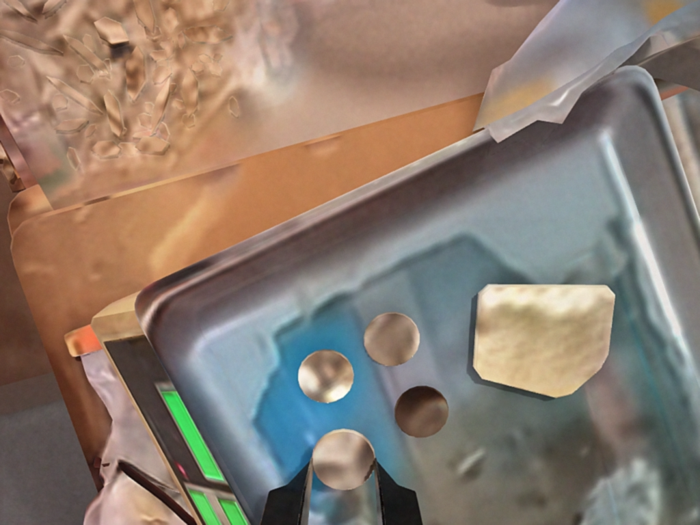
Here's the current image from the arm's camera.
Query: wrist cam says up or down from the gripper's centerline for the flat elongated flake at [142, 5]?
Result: Up
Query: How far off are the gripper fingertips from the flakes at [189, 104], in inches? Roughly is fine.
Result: 10 inches
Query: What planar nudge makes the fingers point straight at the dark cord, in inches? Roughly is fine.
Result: 5 inches left, 4 inches down
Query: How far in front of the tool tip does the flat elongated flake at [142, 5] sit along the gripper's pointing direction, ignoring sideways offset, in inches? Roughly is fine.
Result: 7 inches
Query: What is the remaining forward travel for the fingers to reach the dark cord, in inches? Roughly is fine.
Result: 6 inches
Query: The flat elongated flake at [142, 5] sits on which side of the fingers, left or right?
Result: Left
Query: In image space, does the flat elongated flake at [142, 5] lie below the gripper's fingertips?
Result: No
